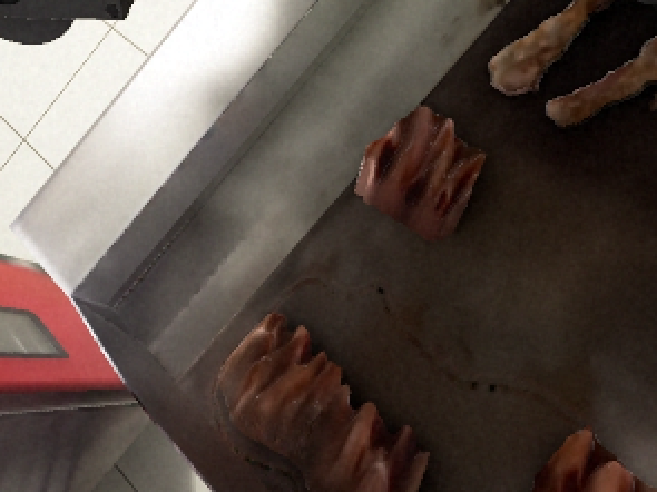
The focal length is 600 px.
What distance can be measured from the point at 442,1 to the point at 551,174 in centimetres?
17.5

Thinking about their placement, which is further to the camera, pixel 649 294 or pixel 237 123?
pixel 237 123

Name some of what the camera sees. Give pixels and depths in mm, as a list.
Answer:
- metal griddle surround (208,453): 430 mm

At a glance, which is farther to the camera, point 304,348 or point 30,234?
point 30,234

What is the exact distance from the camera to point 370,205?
0.487 metres

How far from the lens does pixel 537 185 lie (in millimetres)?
463

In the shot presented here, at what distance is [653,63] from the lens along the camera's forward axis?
0.454m

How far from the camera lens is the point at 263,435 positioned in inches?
18.08

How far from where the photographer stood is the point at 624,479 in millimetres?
400

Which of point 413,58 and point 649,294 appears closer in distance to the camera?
point 649,294

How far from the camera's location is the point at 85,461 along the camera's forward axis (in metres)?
1.347

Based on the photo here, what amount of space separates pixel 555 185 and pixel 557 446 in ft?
0.597

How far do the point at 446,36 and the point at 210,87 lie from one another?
0.650ft

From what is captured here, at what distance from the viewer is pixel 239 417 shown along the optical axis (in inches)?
18.26

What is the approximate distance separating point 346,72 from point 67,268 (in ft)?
0.953

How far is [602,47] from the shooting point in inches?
18.62

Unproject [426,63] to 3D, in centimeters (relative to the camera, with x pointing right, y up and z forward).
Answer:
(7.8, 15.0, 51.0)

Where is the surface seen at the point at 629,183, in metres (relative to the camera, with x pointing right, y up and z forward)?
(0.207, 0.043, 0.450)
